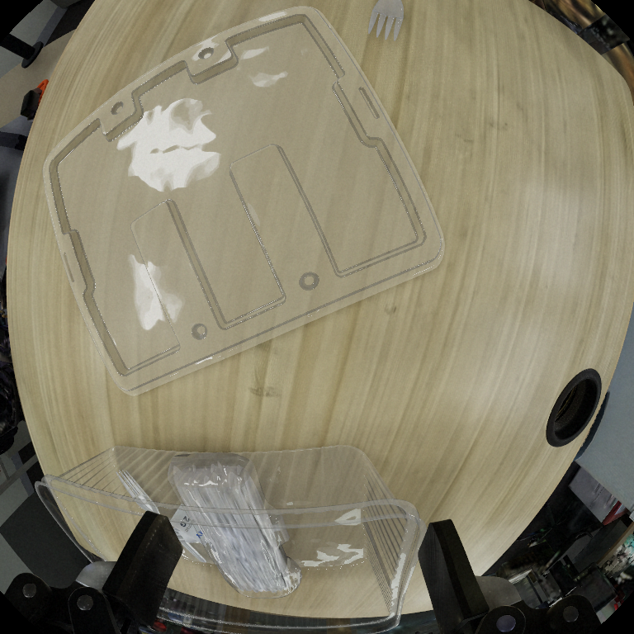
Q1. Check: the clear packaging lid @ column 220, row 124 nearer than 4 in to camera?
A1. No

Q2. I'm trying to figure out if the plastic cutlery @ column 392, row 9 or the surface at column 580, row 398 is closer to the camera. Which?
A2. plastic cutlery @ column 392, row 9

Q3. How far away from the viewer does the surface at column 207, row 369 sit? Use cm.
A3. 19.3

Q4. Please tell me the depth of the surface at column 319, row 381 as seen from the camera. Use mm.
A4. 195

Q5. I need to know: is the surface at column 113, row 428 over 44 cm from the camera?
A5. No

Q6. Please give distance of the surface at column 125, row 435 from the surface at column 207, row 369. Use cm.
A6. 12.0

